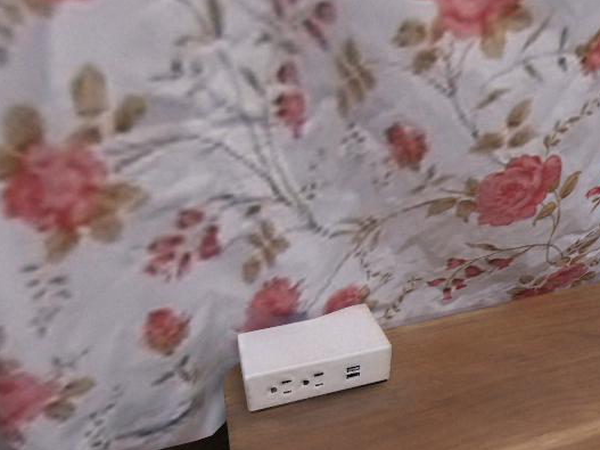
Looking through the camera, pixel (581, 283) is about 55 centimeters away.
The white power socket box at (345, 357) lies at roughly 40 centimeters from the camera.
Going straight from the white power socket box at (345, 357) to pixel (225, 279) covers 13 centimeters.
Pixel (225, 279) and pixel (236, 25) differ in depth, and the closer of them is pixel (236, 25).
Comparing how far pixel (33, 340) and pixel (413, 232) are from the camera, the nearer is pixel (33, 340).
The camera is separated from pixel (200, 281) by 37 centimeters.
